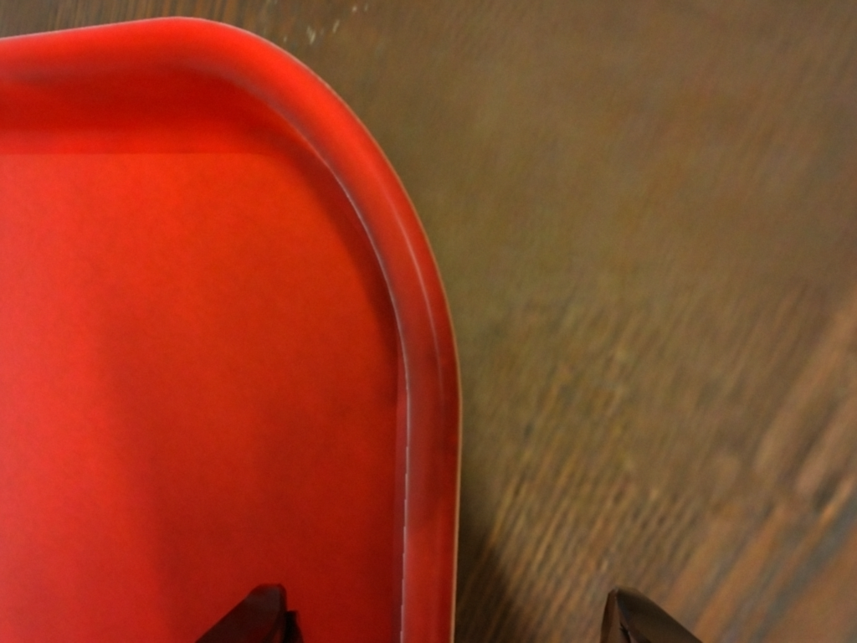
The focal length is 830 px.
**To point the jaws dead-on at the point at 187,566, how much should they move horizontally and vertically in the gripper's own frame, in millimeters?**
left 44, down 24

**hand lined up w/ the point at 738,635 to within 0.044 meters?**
No

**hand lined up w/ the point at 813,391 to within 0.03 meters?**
No

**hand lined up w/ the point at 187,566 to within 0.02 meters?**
No

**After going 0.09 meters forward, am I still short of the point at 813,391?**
No

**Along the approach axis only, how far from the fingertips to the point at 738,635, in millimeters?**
35

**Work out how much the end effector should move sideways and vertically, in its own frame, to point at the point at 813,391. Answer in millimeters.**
right 58, up 10

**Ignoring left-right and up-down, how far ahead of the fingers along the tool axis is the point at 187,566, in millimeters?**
41

